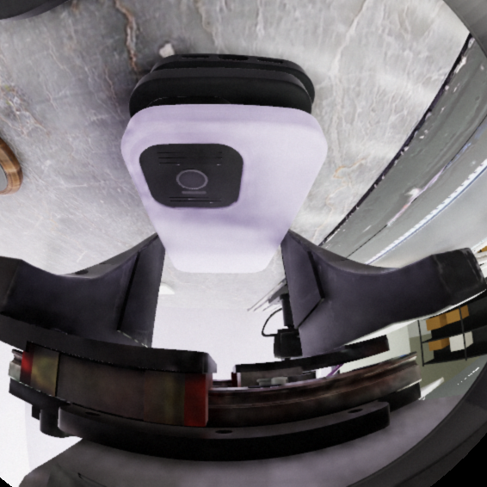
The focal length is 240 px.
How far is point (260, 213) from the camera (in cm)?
11.2
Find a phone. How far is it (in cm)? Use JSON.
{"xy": [247, 196], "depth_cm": 10.0}
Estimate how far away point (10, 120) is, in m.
0.102
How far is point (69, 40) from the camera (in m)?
0.073
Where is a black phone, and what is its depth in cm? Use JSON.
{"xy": [212, 58], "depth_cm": 8.3}
